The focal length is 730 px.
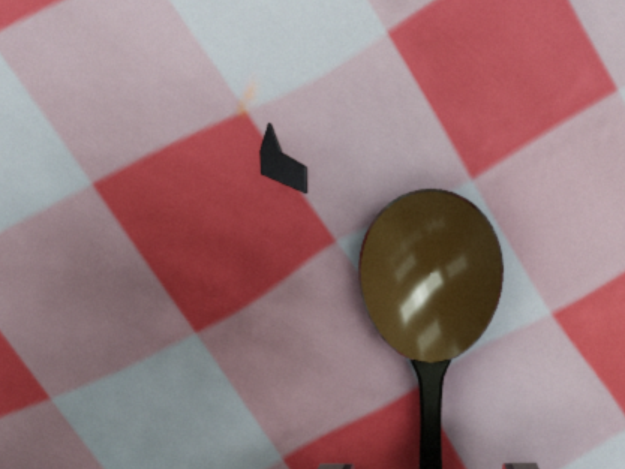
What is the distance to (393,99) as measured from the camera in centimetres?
18.1

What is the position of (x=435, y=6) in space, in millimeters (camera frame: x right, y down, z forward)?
(31, -54, 178)

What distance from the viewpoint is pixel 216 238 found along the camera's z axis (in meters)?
0.190

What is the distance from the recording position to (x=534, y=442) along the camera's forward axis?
180 millimetres

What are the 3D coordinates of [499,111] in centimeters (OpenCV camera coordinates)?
(4.7, -3.0, 17.7)

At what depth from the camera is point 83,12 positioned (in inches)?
7.54

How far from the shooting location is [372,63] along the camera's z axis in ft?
0.594

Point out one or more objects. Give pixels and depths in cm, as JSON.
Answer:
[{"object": "spoon", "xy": [415, 292], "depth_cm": 17.9}]

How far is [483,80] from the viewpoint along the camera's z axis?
177mm

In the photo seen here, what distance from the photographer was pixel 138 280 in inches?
7.63

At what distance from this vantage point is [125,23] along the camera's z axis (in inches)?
7.49
